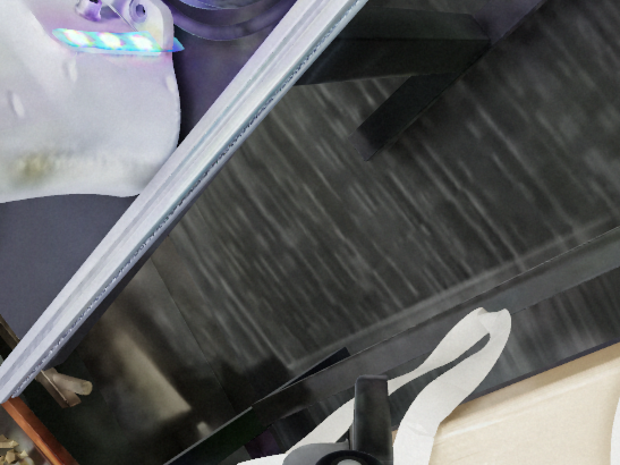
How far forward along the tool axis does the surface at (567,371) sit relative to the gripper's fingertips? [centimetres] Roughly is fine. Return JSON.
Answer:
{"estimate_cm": 21}
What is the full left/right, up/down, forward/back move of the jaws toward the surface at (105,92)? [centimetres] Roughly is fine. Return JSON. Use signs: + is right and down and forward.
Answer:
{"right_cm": -20, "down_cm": -5, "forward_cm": 37}
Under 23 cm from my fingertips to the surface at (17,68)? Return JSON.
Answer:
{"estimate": false}
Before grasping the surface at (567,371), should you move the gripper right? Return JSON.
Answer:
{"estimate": true}
